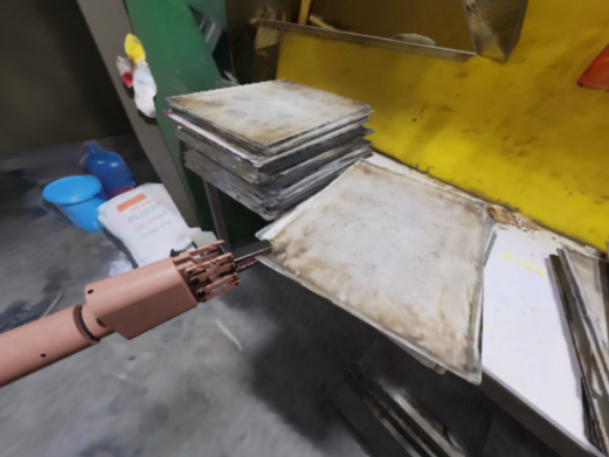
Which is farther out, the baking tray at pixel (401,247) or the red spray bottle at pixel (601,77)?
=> red spray bottle
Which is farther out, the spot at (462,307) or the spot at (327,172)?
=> spot at (327,172)
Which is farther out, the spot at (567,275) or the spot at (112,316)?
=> spot at (567,275)
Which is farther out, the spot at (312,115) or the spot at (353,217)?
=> spot at (312,115)
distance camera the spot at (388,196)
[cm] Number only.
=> 48.2
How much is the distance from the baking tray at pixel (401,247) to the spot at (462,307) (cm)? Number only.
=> 12.3
